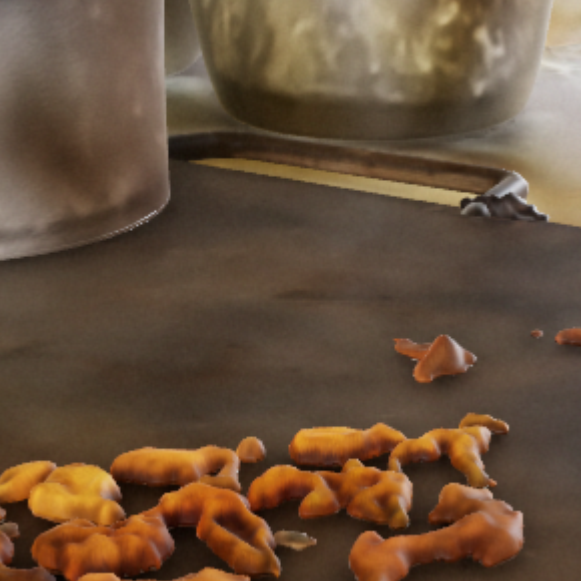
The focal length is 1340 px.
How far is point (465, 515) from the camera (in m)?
0.29
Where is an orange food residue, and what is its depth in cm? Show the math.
Pixel: (253, 543)
Edges: (36, 537), (270, 529)
Apparent span = sqrt((270 - 36)**2 + (537 - 529)**2) = 234 px
Physical span ~ 4.9 cm
Depth = focal length * physical span / apparent span = 1340 * 4.9 / 234 = 28.1 cm
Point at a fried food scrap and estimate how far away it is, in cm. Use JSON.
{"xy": [99, 495], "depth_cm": 29.9}
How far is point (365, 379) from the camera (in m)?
0.37
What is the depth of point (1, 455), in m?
0.33
